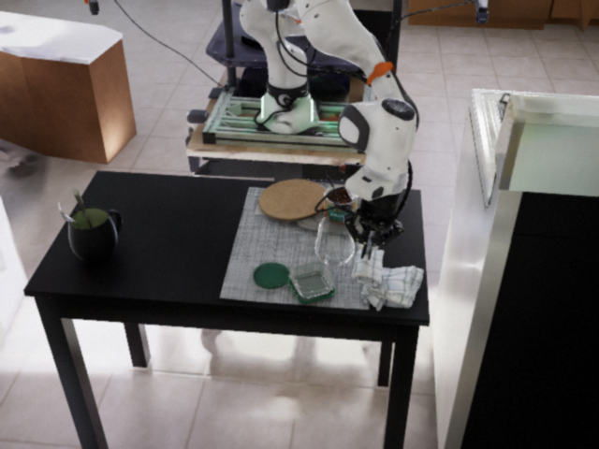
* **the brown circular board at (305, 193) depth estimate:** 6.0 ft
* **viewer distance to the black mug at (97, 241):** 5.2 ft
* **Distance (the white checked towel at (376, 293), the clear container at (311, 278)):** 0.6 ft
